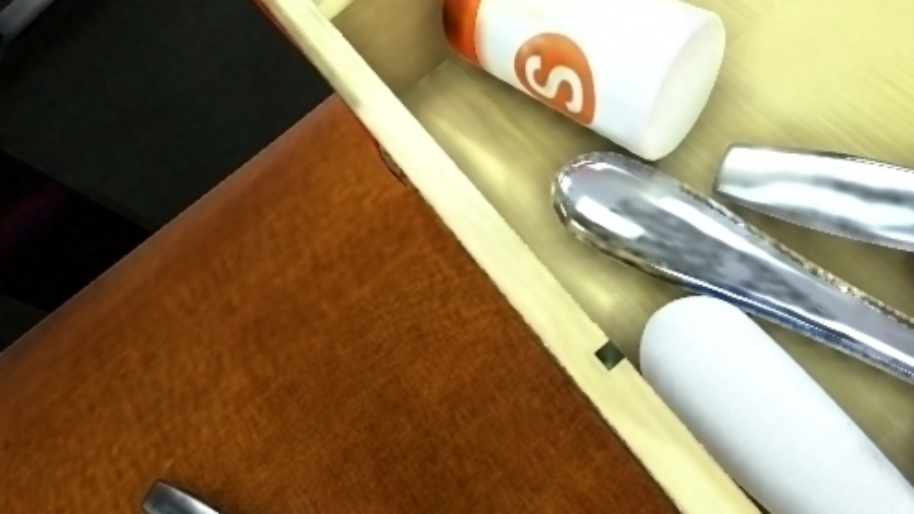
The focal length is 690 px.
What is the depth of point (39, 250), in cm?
45.0
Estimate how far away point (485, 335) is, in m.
0.28
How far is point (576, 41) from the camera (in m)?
0.14
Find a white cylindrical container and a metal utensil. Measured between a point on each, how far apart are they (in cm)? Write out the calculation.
White cylindrical container: pixel (635, 43), depth ~ 13.4 cm
Metal utensil: pixel (822, 187), depth ~ 13.3 cm
Gap in the image plane ~ 4.5 cm
Depth gap = 13.4 - 13.3 = 0.1 cm
Distance = sqrt(gap in the image plane**2 + depth gap**2) = sqrt(4.5**2 + 0.1**2) = 4.5 cm
